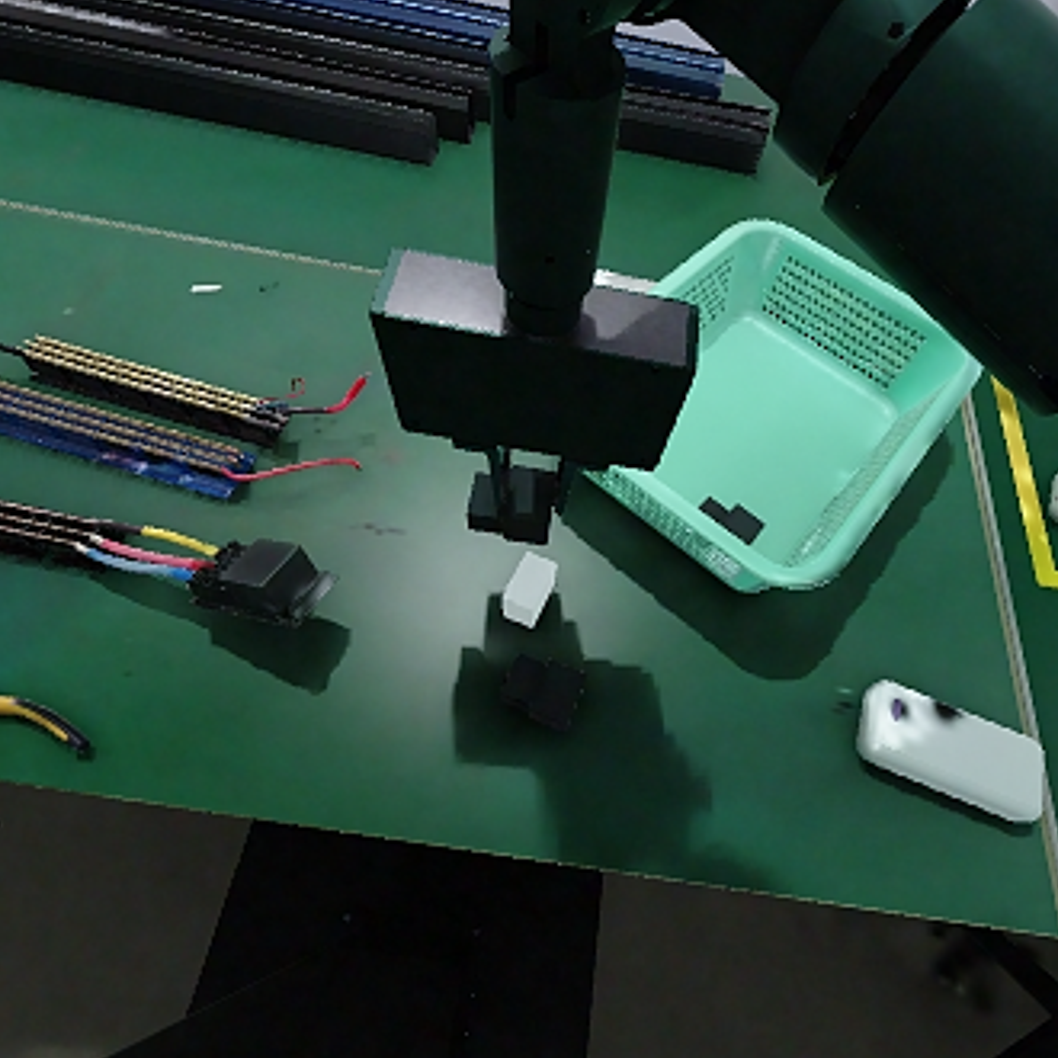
(1) For my lab report, what is the width of the white rounded block located at 963,758? Roughly is fine. Tell me briefly.
Solution: About 7 centimeters across.
(2) Quick one: depth of the white rounded block located at 963,758? Roughly is fine. Tell me briefly.
Solution: Close to 49 centimeters.
(3) The length of the white rounded block located at 963,758 is what? Roughly is fine. Tell me briefly.
Solution: 15 centimeters.
